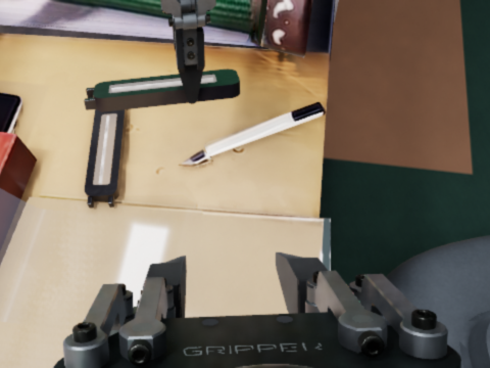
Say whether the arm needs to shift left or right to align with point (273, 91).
right
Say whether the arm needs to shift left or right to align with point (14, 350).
left
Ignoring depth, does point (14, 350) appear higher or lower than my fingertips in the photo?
lower
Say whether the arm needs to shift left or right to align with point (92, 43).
left
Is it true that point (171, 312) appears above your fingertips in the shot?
no
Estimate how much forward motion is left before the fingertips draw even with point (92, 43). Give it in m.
0.396
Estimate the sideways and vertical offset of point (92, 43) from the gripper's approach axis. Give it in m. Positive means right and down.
-0.141, -0.135
